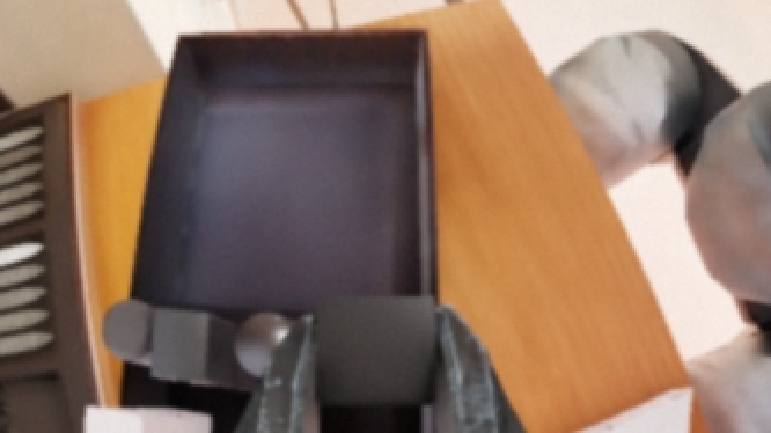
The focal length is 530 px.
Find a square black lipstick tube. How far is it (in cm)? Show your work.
Position in the image: (390, 369)
Edges: (315, 350), (435, 350)
Apparent size = 435 − 315 = 120 px
True size ≈ 2.5 cm
Distance = focal length × true size ÷ apparent size = 530 × 2.5 ÷ 120 = 11.0 cm
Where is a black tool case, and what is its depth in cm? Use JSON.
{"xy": [1, 424], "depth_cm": 18.6}
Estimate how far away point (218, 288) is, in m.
0.230
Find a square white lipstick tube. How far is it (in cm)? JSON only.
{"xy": [635, 431], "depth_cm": 18.0}
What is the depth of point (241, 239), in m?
0.240
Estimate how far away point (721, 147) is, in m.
0.258
